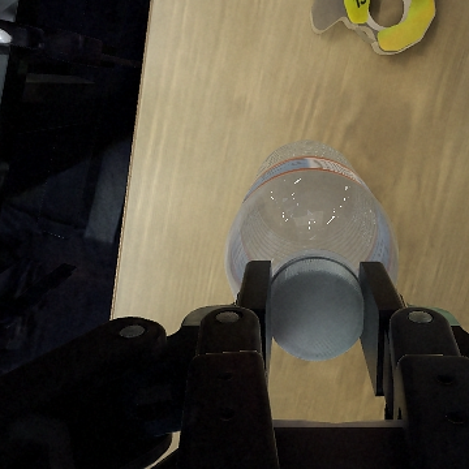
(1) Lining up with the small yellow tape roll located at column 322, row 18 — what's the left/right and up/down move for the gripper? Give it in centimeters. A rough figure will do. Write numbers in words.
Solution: one centimetre to the right, ten centimetres up
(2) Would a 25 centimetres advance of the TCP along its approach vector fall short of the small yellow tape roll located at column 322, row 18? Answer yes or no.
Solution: no
